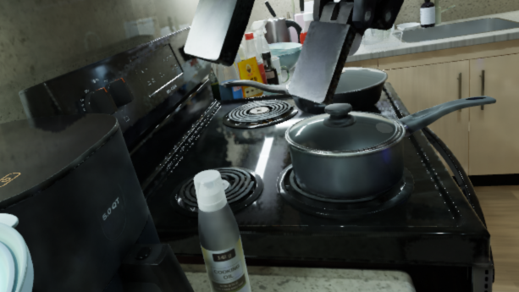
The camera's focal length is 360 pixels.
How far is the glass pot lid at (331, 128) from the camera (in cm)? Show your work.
Actual size ~ 18.8 cm
Endpoints: (288, 128), (401, 128)
Size in the image = 401 - 288 = 113 px
Depth = focal length * actual size / size in the image = 360 * 18.8 / 113 = 59.9 cm
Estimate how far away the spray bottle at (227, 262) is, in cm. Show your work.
Actual size ~ 5.1 cm
Endpoints: (205, 267), (244, 260)
Size in the image = sqrt((244 - 205)**2 + (267 - 260)**2) = 40 px
Depth = focal length * actual size / size in the image = 360 * 5.1 / 40 = 45.9 cm
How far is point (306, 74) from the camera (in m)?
0.17
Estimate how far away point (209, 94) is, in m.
1.28
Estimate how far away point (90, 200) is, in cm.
36.6
